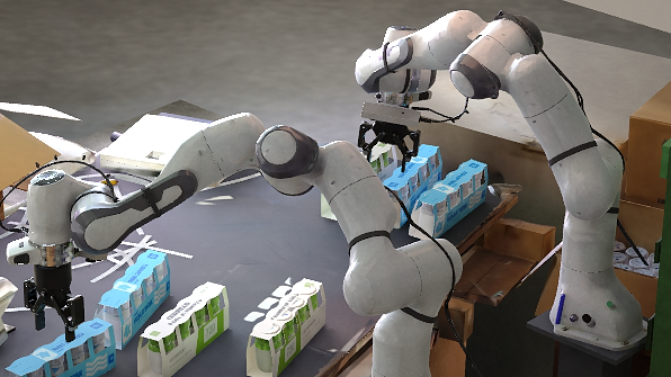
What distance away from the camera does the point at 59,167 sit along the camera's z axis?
17.223 ft

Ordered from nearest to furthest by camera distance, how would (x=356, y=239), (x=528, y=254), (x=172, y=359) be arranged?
(x=356, y=239), (x=172, y=359), (x=528, y=254)

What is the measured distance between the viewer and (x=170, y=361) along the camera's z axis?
437.1 centimetres

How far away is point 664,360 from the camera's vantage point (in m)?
4.44

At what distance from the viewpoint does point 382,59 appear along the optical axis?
4695 millimetres

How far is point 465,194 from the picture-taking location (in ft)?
16.54

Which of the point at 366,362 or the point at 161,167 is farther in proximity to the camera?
the point at 161,167

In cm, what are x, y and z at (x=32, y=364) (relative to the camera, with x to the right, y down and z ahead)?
(-60.1, 34.8, 422.6)

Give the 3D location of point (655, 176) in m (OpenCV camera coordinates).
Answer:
(0.775, -0.030, 5.158)

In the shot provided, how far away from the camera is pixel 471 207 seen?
509.5 cm

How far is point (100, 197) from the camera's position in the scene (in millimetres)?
4124

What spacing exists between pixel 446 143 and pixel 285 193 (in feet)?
5.01

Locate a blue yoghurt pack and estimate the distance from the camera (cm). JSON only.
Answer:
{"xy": [461, 196], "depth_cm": 502.0}

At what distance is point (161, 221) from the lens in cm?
503.7

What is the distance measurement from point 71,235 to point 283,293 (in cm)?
75.5

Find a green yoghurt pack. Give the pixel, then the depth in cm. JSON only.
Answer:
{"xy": [188, 316], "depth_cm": 441.6}

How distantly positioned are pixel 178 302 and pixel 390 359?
753mm

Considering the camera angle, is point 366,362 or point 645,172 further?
point 645,172

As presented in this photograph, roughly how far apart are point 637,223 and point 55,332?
4.872 feet
